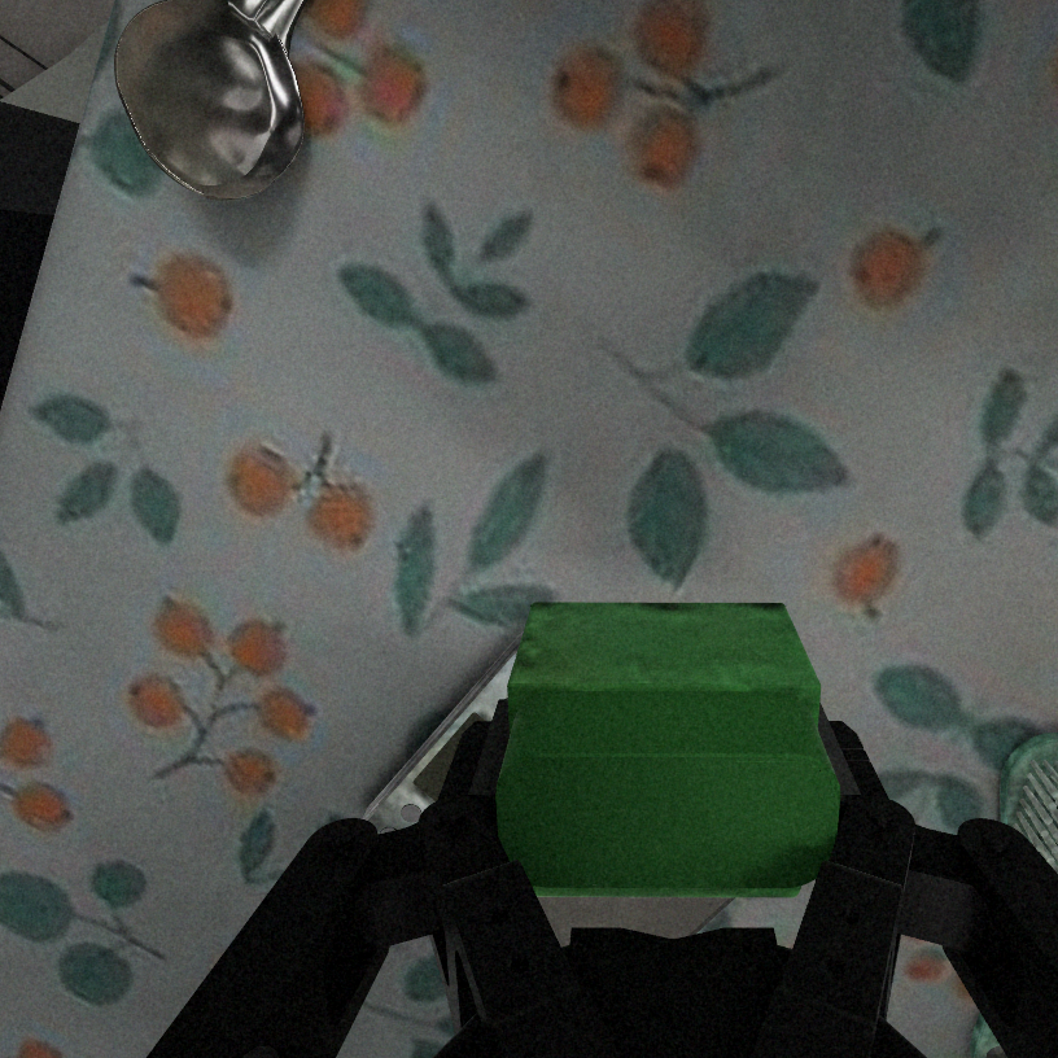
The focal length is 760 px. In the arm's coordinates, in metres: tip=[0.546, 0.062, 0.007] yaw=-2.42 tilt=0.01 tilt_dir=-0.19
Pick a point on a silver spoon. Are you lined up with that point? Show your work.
Silver spoon: at (208, 106)
Going straight down, the gripper lands at: (650, 593)
Offset right in the picture ~ -0.121 m
Offset up in the picture ~ 0.149 m
Picture right, in the arm's axes = (cos(yaw), sin(yaw)) = (cos(-2.42), sin(-2.42)) = (-0.751, -0.661)
Picture up, in the arm's axes = (-sin(yaw), cos(yaw)) = (0.661, -0.751)
Move = offset right * picture right + offset up * picture up = -0.121 * (-0.751, -0.661) + 0.149 * (0.661, -0.751) = (0.189, -0.032) m
New position = tip + move = (0.546, 0.062) + (0.189, -0.032) = (0.735, 0.030) m
Length of the move = sqrt(0.189**2 + (-0.032)**2) = 0.192 m
Lined up (within 0.02 m)? 0.192 >= 0.02, so no
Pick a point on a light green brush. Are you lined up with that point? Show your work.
Light green brush: at (1044, 777)
Going straight down, the gripper lands at: (650, 593)
Offset right in the picture ~ 0.137 m
Offset up in the picture ~ -0.062 m
Picture right, in the arm's axes = (cos(yaw), sin(yaw)) = (cos(-2.42), sin(-2.42)) = (-0.751, -0.661)
Picture up, in the arm's axes = (-sin(yaw), cos(yaw)) = (0.661, -0.751)
Move = offset right * picture right + offset up * picture up = 0.137 * (-0.751, -0.661) + (-0.062) * (0.661, -0.751) = (-0.144, -0.044) m
New position = tip + move = (0.546, 0.062) + (-0.144, -0.044) = (0.402, 0.018) m
Length of the move = sqrt((-0.144)**2 + (-0.044)**2) = 0.151 m
Lined up (within 0.02 m)? 0.151 >= 0.02, so no
